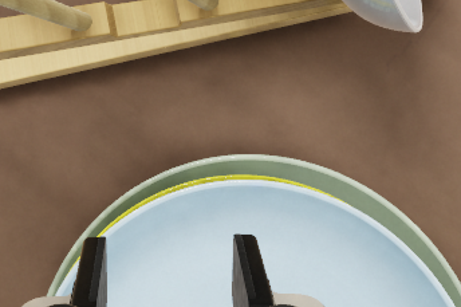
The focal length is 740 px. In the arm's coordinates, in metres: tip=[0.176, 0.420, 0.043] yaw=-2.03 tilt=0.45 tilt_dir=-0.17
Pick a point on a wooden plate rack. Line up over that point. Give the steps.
Wooden plate rack: pixel (43, 39)
Spot straight below the gripper: (200, 240)
Offset right in the picture ≈ -0.064 m
Offset up in the picture ≈ 0.086 m
Picture right, in the arm's axes = (cos(yaw), sin(yaw)) = (cos(-2.03), sin(-2.03)) = (-0.443, -0.896)
Picture up, in the arm's axes = (-sin(yaw), cos(yaw)) = (0.896, -0.443)
Move = offset right × picture right + offset up × picture up = -0.064 × (-0.443, -0.896) + 0.086 × (0.896, -0.443) = (0.105, 0.019) m
New position = tip + move = (0.176, 0.420) + (0.105, 0.019) = (0.281, 0.439) m
Distance to move = √(0.105² + 0.019²) = 0.107 m
Already lined up (within 0.02 m)? 0.107 ≥ 0.02, so no
